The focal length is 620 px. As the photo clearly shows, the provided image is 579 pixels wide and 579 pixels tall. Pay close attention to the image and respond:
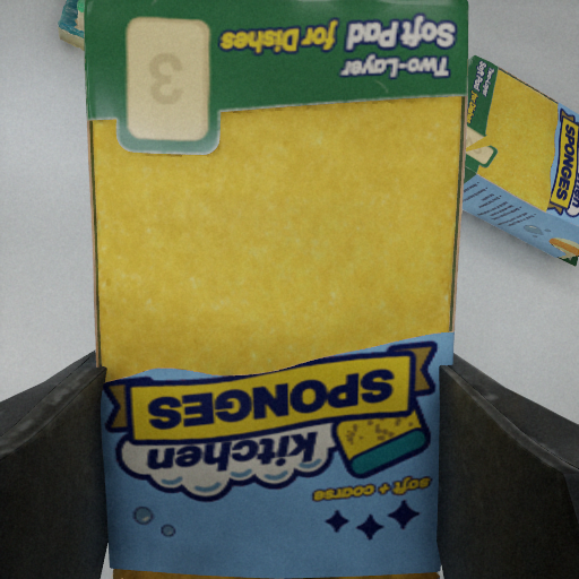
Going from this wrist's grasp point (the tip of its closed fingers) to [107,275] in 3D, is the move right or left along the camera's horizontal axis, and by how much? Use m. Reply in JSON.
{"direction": "left", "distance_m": 0.031}

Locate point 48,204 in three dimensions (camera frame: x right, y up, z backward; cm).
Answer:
(-12.2, 4.3, -31.1)

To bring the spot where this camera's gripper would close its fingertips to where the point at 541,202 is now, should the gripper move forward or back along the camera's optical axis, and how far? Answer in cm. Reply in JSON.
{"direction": "forward", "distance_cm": 20.7}

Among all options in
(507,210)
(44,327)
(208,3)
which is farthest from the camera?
(507,210)

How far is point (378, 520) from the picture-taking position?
12.4 cm

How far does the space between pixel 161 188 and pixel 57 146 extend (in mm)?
233

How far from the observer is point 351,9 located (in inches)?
4.28

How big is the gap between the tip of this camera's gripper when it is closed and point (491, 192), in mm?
249

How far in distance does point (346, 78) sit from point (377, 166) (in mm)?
17

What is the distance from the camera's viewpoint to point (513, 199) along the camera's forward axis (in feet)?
1.141

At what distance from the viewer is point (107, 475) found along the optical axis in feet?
0.403

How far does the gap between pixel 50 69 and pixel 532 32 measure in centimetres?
32.0

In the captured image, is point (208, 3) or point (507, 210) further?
point (507, 210)

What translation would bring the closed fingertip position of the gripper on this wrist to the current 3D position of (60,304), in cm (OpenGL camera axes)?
(-10.9, 0.1, -16.3)

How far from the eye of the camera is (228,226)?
0.114m

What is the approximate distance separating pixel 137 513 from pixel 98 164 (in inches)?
2.72

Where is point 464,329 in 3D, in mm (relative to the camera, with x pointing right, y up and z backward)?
(105, -24, -370)

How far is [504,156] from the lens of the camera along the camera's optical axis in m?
0.344

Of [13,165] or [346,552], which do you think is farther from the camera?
[13,165]

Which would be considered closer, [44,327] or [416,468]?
[416,468]

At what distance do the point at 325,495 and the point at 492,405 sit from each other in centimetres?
4.1

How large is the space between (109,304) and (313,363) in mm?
41

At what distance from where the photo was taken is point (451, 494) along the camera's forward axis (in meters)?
0.116

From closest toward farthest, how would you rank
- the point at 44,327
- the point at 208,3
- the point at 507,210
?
the point at 208,3, the point at 44,327, the point at 507,210

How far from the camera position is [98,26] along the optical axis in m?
0.108

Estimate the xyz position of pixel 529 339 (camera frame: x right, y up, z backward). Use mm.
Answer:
(149, -31, -382)

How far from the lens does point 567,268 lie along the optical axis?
40.1 cm
